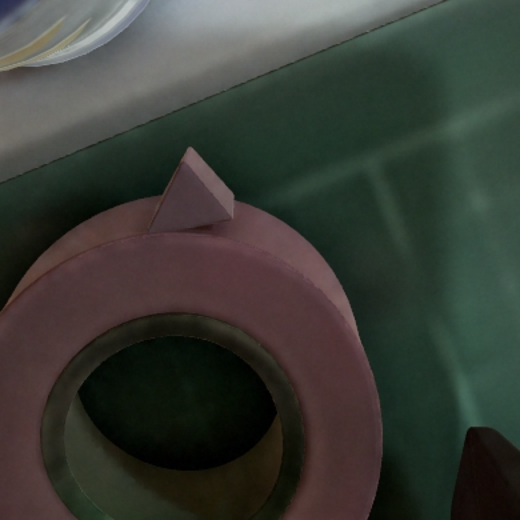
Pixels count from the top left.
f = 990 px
Tell me the distance between the camera and point 120,387. Use cm. Answer: About 11.7 cm.
how much sideways and how much vertical for the gripper to target point 419,80
Use cm. Answer: Right 2.6 cm / up 3.9 cm.
Compute the lateral displacement of point 120,387 from the center of the fingertips. Use cm. Answer: Left 0.9 cm.
Q: lateral offset of point 348,294 from the end effector's fingertips. Use cm. Answer: Right 1.8 cm.
Tell me whether the jaws would still fall short of point 419,80 once pushed 1 cm along their axis. Answer: Yes.
Would the hand remain short of point 348,294 following a 3 cm forward move along its axis? Answer: No.
